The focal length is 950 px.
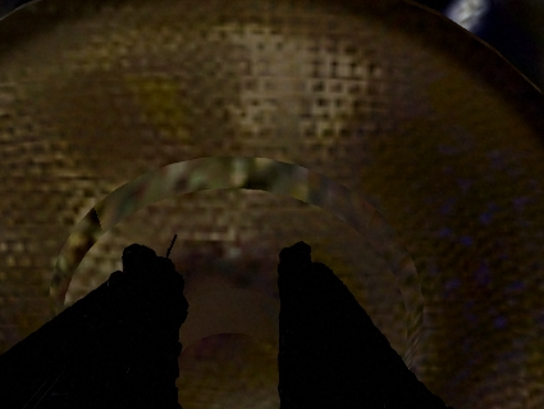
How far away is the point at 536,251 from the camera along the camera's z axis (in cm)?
9.7

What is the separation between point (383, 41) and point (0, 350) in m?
0.055

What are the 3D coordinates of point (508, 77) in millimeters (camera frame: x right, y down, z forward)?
(22, -12, 86)

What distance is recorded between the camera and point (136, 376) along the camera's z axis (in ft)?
0.245

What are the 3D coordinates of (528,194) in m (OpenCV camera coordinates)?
(0.025, -0.001, 0.093)

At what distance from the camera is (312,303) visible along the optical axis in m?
0.078

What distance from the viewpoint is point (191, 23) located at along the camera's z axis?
0.085 m

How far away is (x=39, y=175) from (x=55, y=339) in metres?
0.030

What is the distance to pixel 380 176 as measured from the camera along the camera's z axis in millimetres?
95

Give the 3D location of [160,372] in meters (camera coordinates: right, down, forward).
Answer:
(-0.010, 0.015, 0.084)

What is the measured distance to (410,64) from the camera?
8.6 cm

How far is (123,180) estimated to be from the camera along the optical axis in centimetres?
9.6

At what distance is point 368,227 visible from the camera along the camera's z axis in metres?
0.096

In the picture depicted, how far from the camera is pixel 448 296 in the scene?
0.335 feet

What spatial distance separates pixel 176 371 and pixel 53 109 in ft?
0.092
